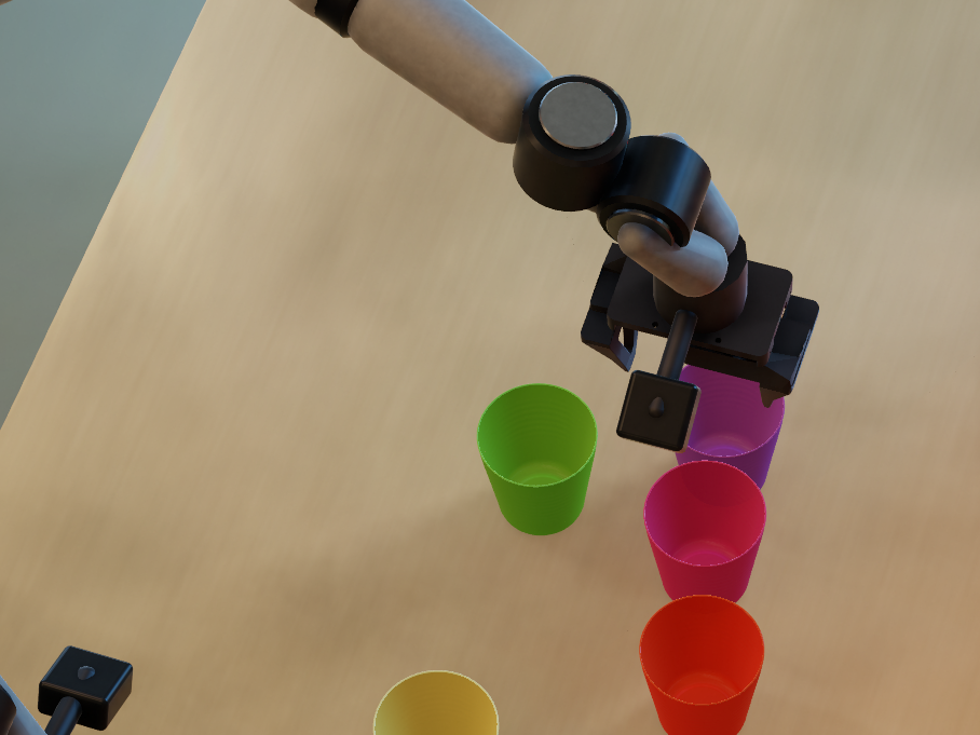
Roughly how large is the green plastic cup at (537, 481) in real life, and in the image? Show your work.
Real size ≈ 10.0 cm
Edge pixels: (537, 383), (537, 535)
Size in pixels = 535 - 383 = 152 px
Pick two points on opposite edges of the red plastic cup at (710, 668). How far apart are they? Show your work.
Real size ≈ 7.7 cm
Edge pixels: (648, 689), (764, 650)
Size in pixels = √((764 - 648)² + (689 - 650)²) = 122 px
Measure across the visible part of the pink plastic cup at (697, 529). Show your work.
Real size ≈ 7.4 cm
Edge pixels: (646, 528), (762, 532)
Size in pixels = √((762 - 646)² + (532 - 528)²) = 116 px
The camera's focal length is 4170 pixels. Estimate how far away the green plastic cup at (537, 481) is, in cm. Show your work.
Depth = focal length · real size / size in pixels = 4170 · 10.0 / 152 = 274.3 cm
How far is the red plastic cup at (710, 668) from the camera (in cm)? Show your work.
Depth = focal length · real size / size in pixels = 4170 · 7.7 / 122 = 263.2 cm
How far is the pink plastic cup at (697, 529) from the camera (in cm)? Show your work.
Depth = focal length · real size / size in pixels = 4170 · 7.4 / 116 = 266.0 cm
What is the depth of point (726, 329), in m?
2.536
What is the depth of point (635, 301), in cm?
255.0
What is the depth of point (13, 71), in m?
3.850
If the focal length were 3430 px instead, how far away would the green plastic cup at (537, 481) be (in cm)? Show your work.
Depth = focal length · real size / size in pixels = 3430 · 10.0 / 152 = 225.7 cm
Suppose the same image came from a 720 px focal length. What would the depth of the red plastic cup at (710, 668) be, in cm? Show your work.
Depth = focal length · real size / size in pixels = 720 · 7.7 / 122 = 45.4 cm
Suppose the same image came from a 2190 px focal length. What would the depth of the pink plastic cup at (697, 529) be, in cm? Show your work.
Depth = focal length · real size / size in pixels = 2190 · 7.4 / 116 = 139.7 cm
